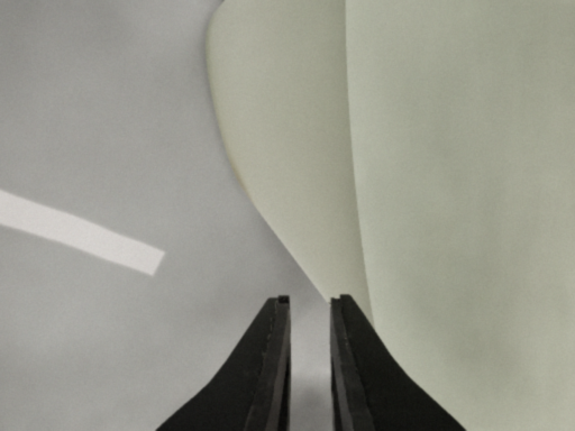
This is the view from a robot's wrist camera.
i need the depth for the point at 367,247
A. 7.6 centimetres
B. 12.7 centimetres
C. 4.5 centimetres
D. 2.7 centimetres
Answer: B. 12.7 centimetres
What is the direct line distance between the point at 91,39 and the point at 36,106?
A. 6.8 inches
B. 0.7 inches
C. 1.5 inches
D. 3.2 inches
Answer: D. 3.2 inches
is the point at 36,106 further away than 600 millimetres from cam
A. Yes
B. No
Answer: B. No
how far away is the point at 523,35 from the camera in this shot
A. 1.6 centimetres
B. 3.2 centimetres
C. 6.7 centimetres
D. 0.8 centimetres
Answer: C. 6.7 centimetres
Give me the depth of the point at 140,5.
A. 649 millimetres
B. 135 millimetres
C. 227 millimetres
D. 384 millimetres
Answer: D. 384 millimetres
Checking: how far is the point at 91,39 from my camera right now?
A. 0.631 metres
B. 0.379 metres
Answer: B. 0.379 metres
